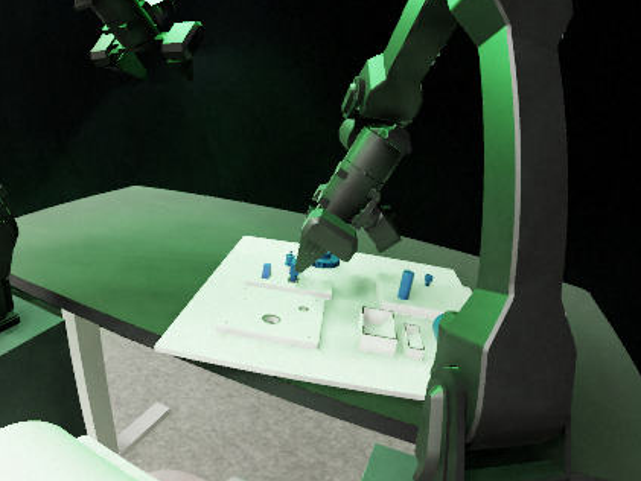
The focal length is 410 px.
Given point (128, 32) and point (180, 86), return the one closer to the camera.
Point (128, 32).

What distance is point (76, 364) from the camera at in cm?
89.9 cm.

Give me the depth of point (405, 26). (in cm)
35.0 cm.

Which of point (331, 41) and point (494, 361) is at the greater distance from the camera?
Point (331, 41).

